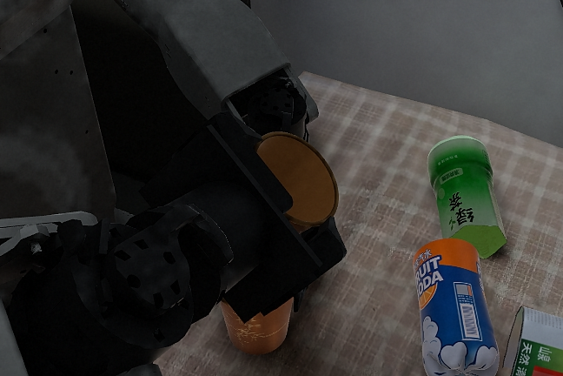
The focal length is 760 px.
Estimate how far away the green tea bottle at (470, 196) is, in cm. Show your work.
Physical size ≈ 6.1 cm
Edges: (437, 204), (494, 191)
Apparent size = √((494 - 437)² + (204 - 191)²) = 58 px
Distance from the camera = focal length · physical size / apparent size = 760 · 6.1 / 58 = 79.9 cm
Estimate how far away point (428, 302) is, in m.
0.677
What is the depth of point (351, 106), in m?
0.931
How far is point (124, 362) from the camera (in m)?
0.311
